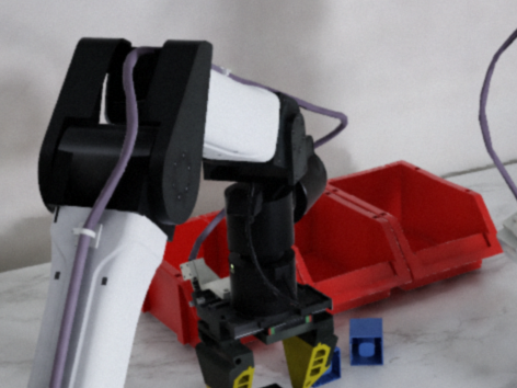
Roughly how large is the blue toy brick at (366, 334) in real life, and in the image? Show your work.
Physical size ≈ 4.8 cm
Edge pixels: (366, 317), (366, 365)
Size in pixels = 365 - 317 = 48 px
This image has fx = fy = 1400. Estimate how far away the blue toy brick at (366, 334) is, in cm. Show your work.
Distance from the camera = focal length · physical size / size in pixels = 1400 · 4.8 / 48 = 140.0 cm
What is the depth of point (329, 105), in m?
1.699
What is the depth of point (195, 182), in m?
0.928
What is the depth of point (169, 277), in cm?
139.9
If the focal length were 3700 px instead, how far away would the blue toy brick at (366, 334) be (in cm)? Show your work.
Distance from the camera = focal length · physical size / size in pixels = 3700 · 4.8 / 48 = 370.0 cm
